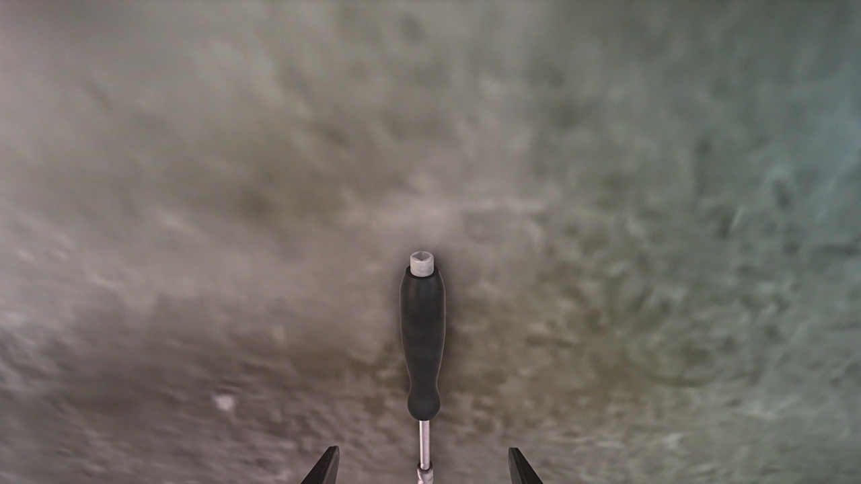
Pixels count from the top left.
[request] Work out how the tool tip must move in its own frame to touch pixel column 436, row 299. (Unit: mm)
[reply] Move the gripper 5 mm right, 27 mm up and 60 mm forward.
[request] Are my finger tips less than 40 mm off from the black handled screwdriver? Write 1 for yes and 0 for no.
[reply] 0
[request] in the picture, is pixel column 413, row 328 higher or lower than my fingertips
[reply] In the picture, pixel column 413, row 328 appears higher than the fingertips.
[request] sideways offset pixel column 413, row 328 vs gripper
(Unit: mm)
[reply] Approximately 6 mm left.
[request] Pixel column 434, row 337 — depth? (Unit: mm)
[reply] About 198 mm from the camera.
